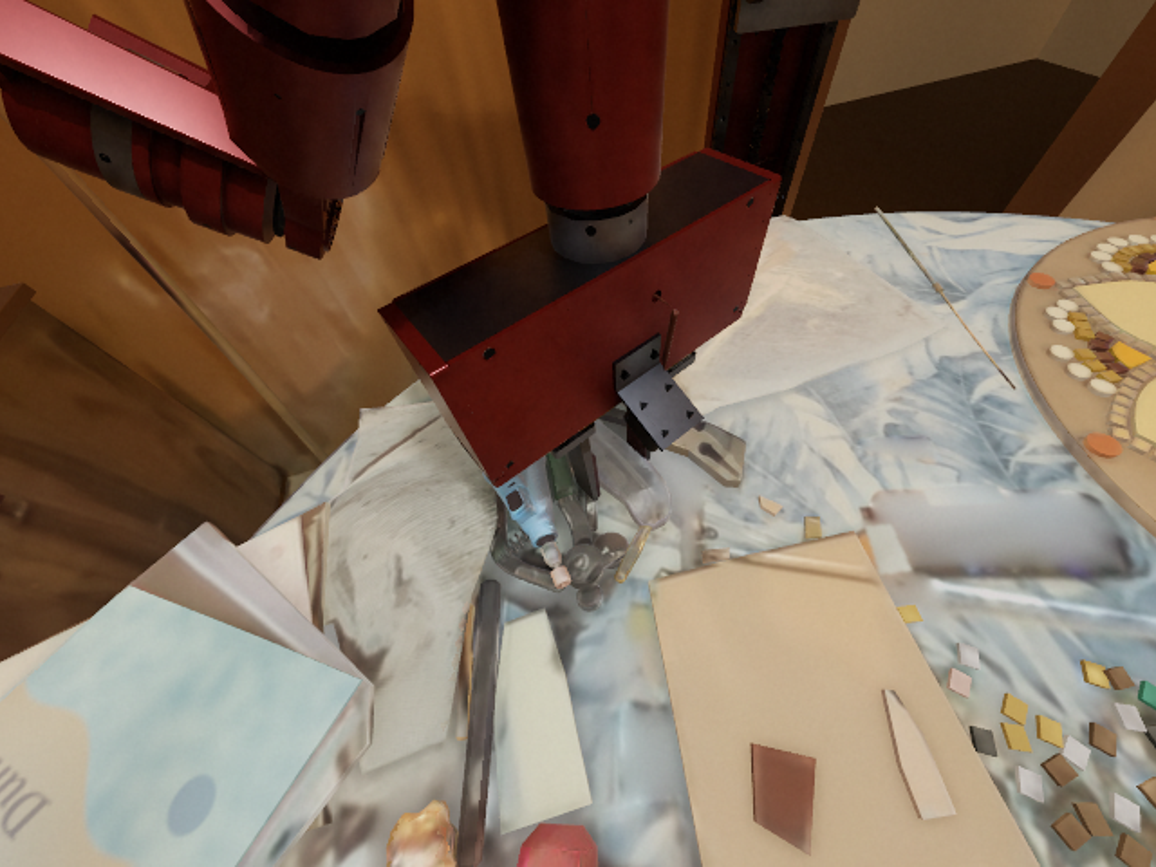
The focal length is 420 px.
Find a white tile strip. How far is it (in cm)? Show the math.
Position in the image: (535, 701)
Opposite edges: (494, 727), (572, 711)
Size in pixels = sqrt((572 - 494)^2 + (727 - 711)^2) = 80 px
Real size ≈ 4.2 cm
Depth = focal length * real size / size in pixels = 420 * 4.2 / 80 = 22.1 cm
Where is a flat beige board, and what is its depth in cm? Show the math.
Position in the image: (808, 665)
Opposite edges: (679, 749), (946, 698)
Size in pixels = sqrt((946 - 679)^2 + (749 - 698)^2) = 272 px
Real size ≈ 14.0 cm
Depth = focal length * real size / size in pixels = 420 * 14.0 / 272 = 21.6 cm
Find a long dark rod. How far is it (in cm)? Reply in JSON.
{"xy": [475, 734], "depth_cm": 21.6}
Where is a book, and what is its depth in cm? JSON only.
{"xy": [210, 569], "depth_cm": 24.5}
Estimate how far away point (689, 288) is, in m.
0.180
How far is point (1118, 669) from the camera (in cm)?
21.6
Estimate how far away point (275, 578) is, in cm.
24.4
